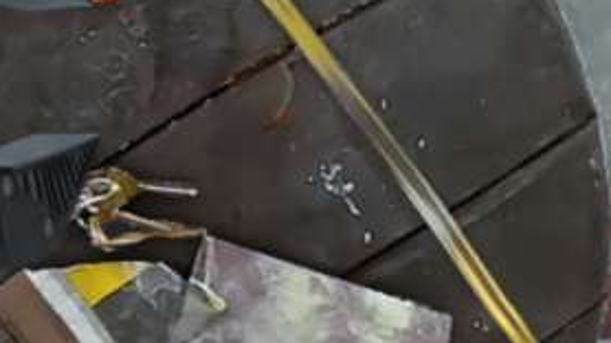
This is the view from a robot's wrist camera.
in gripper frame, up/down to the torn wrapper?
114 mm down
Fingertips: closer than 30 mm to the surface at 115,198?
no
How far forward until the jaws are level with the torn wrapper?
48 mm
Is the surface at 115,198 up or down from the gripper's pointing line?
down
